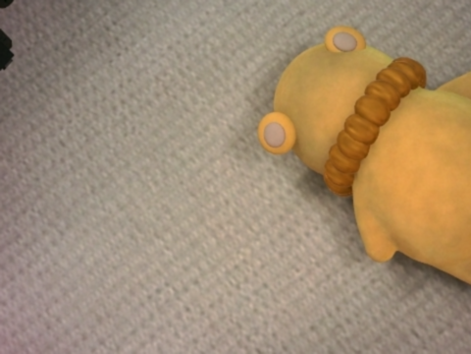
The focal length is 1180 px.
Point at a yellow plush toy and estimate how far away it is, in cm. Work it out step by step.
Position in the image: (425, 195)
Edges: (385, 260), (437, 88)
Size in pixels = sqrt((437 - 385)^2 + (260 - 88)^2) = 180 px
Real size ≈ 12.1 cm
Depth = focal length * real size / size in pixels = 1180 * 12.1 / 180 = 79.3 cm
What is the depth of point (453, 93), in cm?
80.4
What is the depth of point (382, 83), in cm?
78.2
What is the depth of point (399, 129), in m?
0.772
